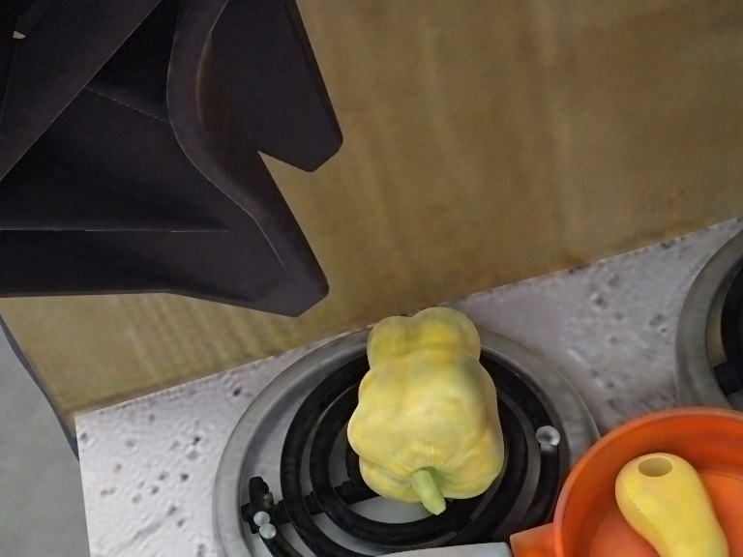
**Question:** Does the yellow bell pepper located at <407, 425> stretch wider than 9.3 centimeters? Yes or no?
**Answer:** No.

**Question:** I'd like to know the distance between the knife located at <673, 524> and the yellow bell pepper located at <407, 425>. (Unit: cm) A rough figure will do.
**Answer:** 8 centimeters.

